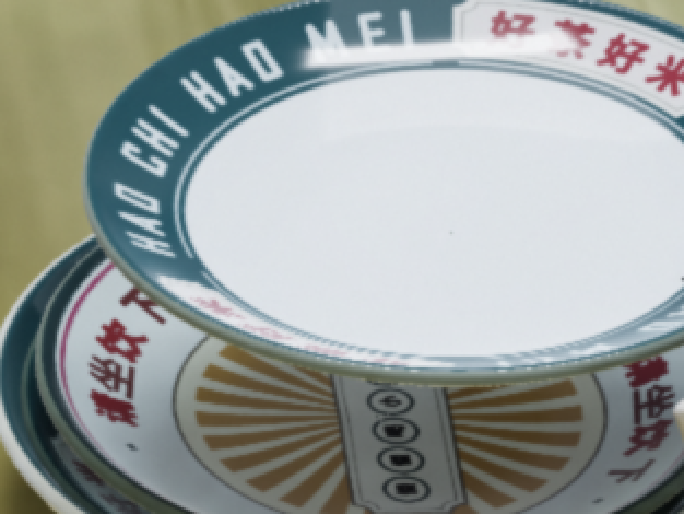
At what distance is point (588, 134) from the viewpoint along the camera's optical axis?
1.12 m

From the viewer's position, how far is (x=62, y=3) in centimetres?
139.8

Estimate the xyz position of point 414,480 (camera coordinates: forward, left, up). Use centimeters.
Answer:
(112.7, -1.9, -5.9)

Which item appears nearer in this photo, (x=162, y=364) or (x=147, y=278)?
(x=147, y=278)

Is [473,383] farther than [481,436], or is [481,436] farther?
[481,436]

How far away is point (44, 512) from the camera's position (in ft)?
3.81

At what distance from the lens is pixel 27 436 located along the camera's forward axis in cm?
112.6

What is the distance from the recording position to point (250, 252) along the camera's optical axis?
1072 mm

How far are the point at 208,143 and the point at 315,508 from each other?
10.0 cm

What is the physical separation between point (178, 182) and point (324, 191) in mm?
39

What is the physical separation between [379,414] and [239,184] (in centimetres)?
9.0

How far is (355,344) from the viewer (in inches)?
40.61

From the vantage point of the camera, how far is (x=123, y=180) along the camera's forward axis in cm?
107.9

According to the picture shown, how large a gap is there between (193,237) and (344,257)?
3.9cm

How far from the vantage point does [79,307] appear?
116.0 cm

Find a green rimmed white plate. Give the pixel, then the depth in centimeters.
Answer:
(355, 235), 108.3 centimeters

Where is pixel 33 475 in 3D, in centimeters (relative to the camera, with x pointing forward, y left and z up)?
(110.2, 8.0, -5.7)
